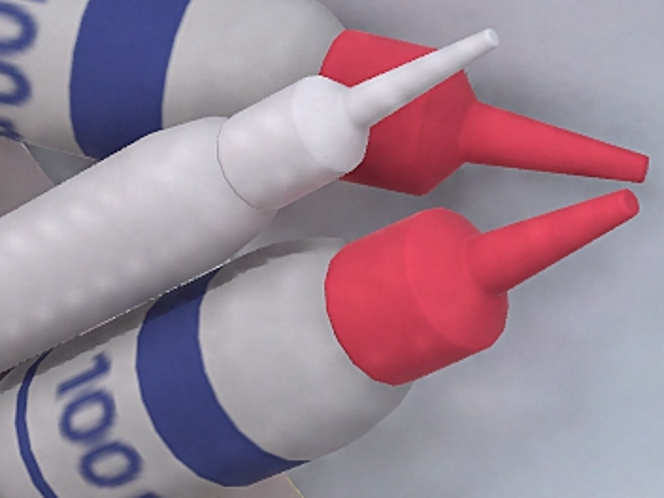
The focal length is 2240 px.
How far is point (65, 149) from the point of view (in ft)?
1.325

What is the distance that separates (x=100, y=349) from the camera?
15.62 inches

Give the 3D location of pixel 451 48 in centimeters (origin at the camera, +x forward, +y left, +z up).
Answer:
(33.8, -1.8, 3.0)

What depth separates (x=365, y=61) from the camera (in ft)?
1.256

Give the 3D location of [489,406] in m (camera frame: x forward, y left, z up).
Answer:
(0.449, -0.032, -0.032)

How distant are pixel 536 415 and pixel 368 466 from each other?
44mm

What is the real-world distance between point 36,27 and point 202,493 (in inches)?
3.41

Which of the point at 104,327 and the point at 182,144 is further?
the point at 104,327

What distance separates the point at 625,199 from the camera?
34.0 centimetres

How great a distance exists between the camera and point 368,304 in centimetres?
35.9

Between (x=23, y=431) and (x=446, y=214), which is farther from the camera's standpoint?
(x=23, y=431)

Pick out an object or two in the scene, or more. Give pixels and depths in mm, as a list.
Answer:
- slim white glue bottle (117, 248): 374 mm

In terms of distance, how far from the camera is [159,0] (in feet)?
1.270

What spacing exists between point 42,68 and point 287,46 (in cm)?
4.4

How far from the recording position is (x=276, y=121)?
1.160ft

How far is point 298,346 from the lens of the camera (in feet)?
1.200

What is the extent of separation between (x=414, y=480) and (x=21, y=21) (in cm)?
13.7
